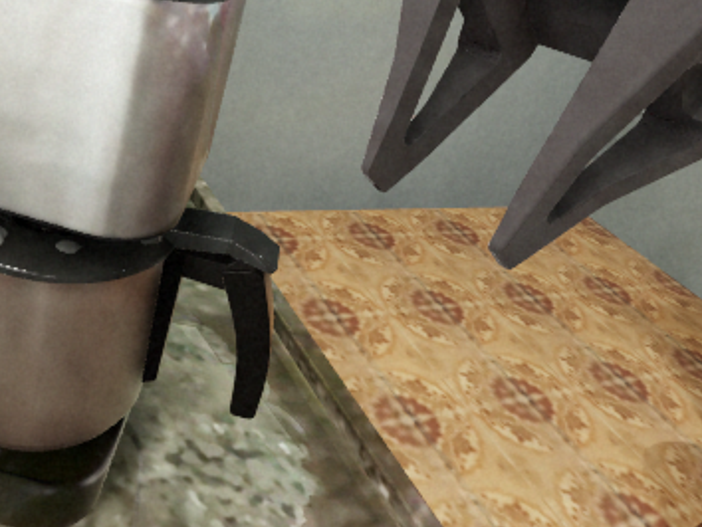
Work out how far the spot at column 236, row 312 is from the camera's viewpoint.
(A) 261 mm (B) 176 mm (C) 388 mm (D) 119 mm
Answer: C
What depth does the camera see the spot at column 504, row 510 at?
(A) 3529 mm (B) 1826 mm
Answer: B
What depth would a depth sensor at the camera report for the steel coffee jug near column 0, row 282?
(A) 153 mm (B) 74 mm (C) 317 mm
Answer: C
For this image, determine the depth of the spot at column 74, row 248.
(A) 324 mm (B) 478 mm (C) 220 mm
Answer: A
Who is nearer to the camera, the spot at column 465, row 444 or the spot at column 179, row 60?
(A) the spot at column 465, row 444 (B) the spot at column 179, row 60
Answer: B
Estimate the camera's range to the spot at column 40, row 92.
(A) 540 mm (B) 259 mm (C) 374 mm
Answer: B
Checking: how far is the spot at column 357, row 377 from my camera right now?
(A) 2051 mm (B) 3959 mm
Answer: A
